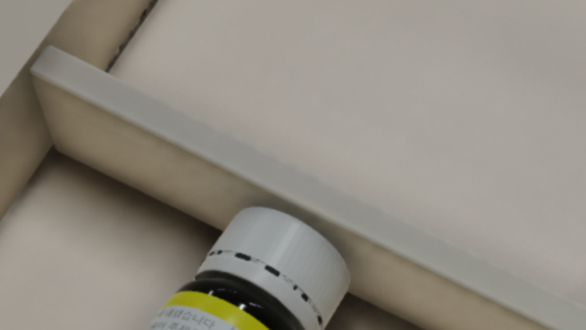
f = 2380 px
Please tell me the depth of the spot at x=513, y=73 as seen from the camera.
16.2 in
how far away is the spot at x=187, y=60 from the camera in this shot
16.2 in
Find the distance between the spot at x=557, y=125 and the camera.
15.9 in
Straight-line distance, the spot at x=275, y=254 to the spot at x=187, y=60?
2.3 in
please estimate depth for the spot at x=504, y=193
15.7 in
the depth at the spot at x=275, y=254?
14.3 in
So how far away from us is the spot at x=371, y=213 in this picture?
14.4 in
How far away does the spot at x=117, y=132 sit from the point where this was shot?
15.0 in
